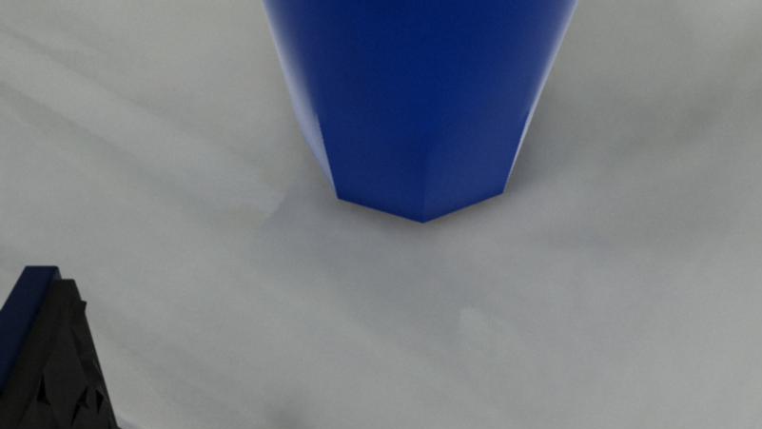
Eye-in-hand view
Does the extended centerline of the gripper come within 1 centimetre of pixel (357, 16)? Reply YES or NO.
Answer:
NO.
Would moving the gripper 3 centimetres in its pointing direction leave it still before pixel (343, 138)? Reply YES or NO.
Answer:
YES.
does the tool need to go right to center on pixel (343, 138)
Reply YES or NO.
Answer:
NO.
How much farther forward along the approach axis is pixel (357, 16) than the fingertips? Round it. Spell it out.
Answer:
Seven centimetres.
